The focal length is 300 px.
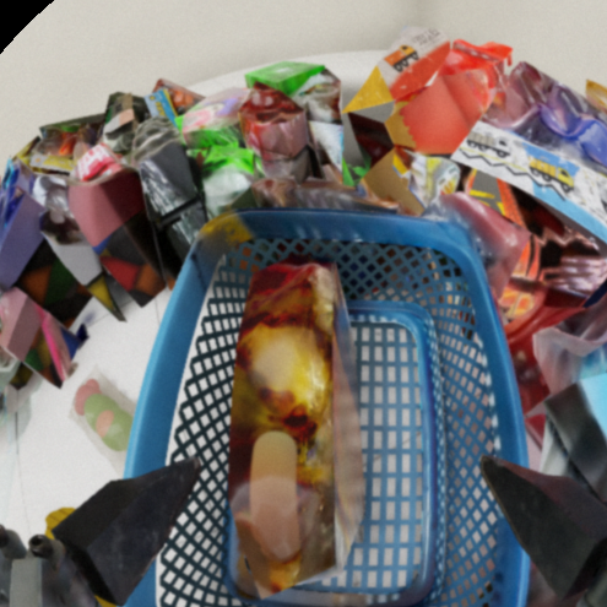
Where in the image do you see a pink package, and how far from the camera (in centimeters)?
[488,228], 24.5 centimeters

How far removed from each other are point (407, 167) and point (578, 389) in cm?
30.2

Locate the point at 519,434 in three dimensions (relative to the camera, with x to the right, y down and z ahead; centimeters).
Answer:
(16.5, 9.8, 17.4)

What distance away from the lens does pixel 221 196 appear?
34.7cm

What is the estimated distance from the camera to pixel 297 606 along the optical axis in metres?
0.20

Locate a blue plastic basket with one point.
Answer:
(218, 239)

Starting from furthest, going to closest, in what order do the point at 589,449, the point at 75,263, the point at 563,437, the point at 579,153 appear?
the point at 75,263, the point at 579,153, the point at 563,437, the point at 589,449

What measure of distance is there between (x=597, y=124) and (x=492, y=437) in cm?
30.3

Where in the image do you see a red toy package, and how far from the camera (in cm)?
[480,71], 21.0 cm

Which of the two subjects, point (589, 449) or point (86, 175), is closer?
point (589, 449)

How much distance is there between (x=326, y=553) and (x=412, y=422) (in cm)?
20.1

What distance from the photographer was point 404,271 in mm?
394

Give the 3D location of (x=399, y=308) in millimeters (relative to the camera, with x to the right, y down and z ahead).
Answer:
(128, 5, 393)

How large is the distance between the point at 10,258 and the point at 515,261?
63.6 cm

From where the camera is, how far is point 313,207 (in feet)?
1.07

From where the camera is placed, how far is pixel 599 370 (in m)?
0.11

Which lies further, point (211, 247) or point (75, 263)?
point (75, 263)

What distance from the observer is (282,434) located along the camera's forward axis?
0.21m

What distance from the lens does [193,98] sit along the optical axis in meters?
0.58

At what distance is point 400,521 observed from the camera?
0.25 meters
